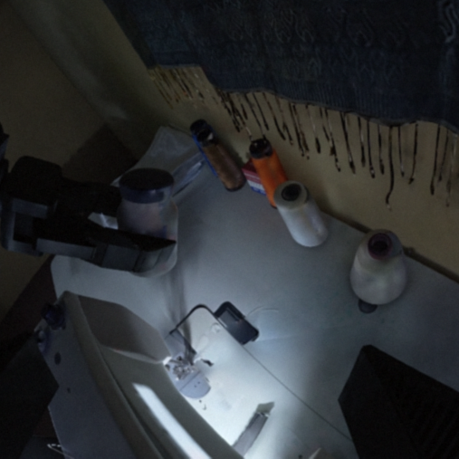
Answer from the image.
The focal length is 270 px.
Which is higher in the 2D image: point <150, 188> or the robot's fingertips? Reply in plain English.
Point <150, 188> is higher in the 2D image.
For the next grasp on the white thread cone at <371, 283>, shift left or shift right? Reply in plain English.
Looks like right.
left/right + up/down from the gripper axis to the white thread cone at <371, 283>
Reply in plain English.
To line the gripper up with the white thread cone at <371, 283> in its own frame, it should move 17.3cm right and 9.2cm down.
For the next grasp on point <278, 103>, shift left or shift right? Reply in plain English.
Looks like right.
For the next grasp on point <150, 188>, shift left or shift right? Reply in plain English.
Looks like left.
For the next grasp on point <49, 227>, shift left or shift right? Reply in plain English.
Looks like left.
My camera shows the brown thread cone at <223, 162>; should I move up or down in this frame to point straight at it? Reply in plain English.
Go up to aim at the brown thread cone at <223, 162>.
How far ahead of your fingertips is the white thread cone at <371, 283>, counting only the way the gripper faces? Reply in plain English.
Still 16.7cm.
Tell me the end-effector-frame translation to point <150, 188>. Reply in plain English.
The fingertips will meet point <150, 188> after a gripper-frame move of 5.6cm left, 2.0cm up and 15.4cm forward.
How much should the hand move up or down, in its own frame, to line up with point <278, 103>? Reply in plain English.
Approximately 9.7cm up.
